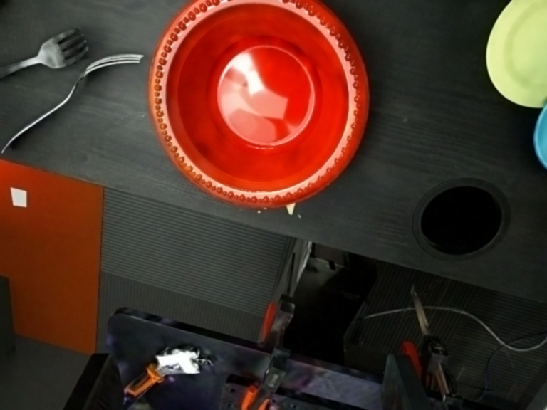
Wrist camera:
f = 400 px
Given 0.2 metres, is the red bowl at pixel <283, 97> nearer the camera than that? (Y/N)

N

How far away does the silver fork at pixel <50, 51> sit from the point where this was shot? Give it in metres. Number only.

0.376

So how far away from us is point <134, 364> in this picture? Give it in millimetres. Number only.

505

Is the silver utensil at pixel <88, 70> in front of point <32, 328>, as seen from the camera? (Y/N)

Y

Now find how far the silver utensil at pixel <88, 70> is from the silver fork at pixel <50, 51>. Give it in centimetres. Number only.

5.6

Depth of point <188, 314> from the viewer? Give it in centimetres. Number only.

144.8

